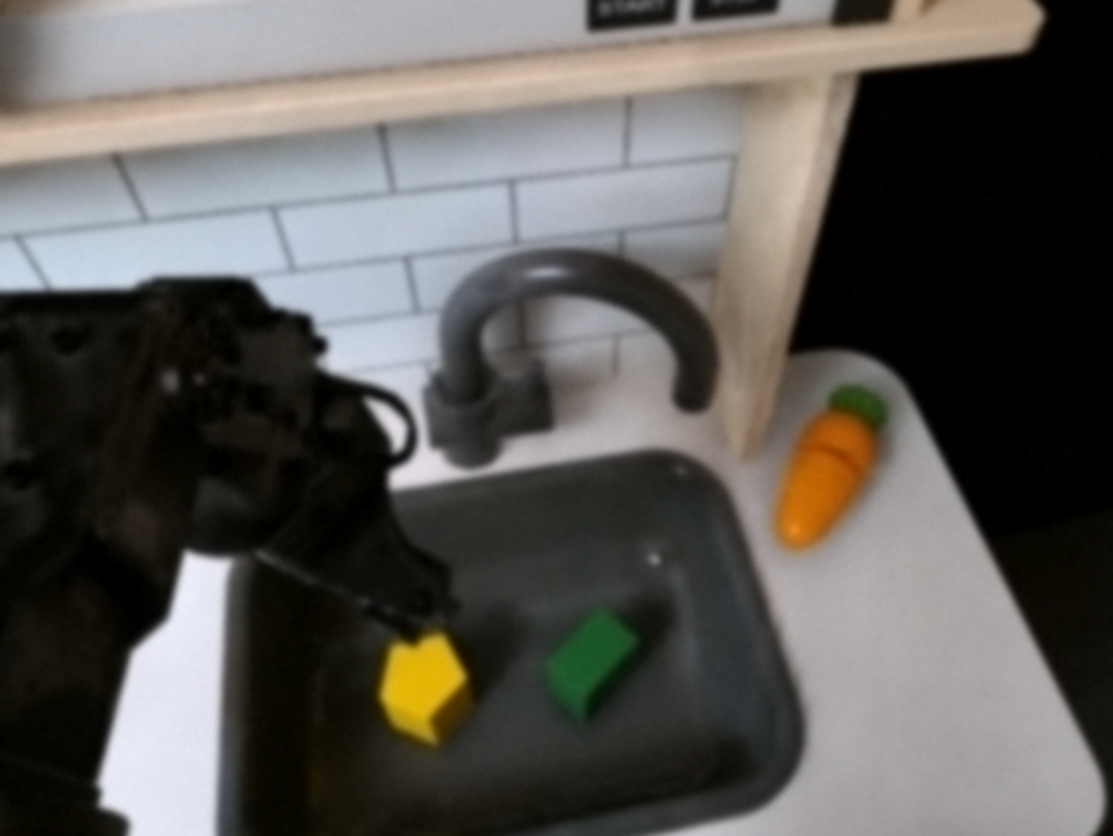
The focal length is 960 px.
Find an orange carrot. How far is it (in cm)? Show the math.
Position in the image: (825, 462)
Edge pixels: (796, 452), (862, 485)
Apparent size = √((862 - 796)² + (485 - 452)²) = 74 px
Physical size ≈ 3.5 cm
Distance = focal length × physical size / apparent size = 960 × 3.5 / 74 = 45.4 cm
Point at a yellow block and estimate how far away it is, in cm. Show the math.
Position in the image: (409, 690)
Edge pixels: (385, 710), (463, 671)
Apparent size = √((463 - 385)² + (710 - 671)²) = 87 px
Physical size ≈ 4.1 cm
Distance = focal length × physical size / apparent size = 960 × 4.1 / 87 = 45.2 cm
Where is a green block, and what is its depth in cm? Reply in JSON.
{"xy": [599, 670], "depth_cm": 45.1}
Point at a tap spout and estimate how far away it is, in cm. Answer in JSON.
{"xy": [564, 276], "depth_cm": 38.4}
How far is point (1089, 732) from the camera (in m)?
0.968
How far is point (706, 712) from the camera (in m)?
0.475
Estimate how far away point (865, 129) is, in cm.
150.0
